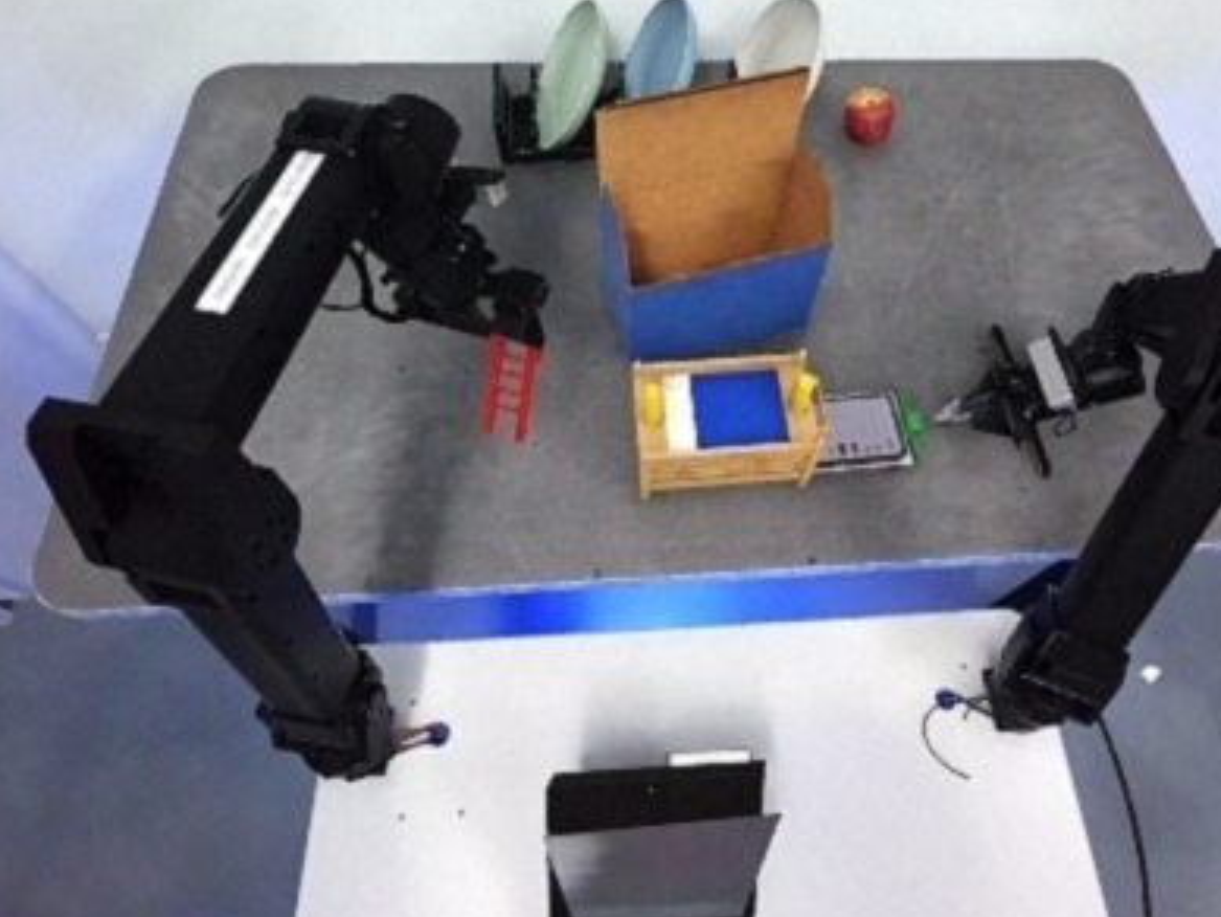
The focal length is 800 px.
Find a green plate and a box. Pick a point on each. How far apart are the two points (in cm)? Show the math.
Green plate: pixel (560, 102), depth ≈ 108.5 cm
Box: pixel (748, 243), depth ≈ 99.3 cm
Gap in the image plane ≈ 32.3 cm
Depth gap = 108.5 − 99.3 = 9.2 cm
Distance = √(gap in the image plane² + depth gap²) = √(32.3² + 9.2²) = 33.6 cm
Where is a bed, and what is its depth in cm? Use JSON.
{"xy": [761, 466], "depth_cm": 81.0}
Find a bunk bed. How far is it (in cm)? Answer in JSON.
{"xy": [761, 422], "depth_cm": 79.8}
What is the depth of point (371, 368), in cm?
90.3
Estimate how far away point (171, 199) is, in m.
1.011
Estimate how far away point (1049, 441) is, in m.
0.901
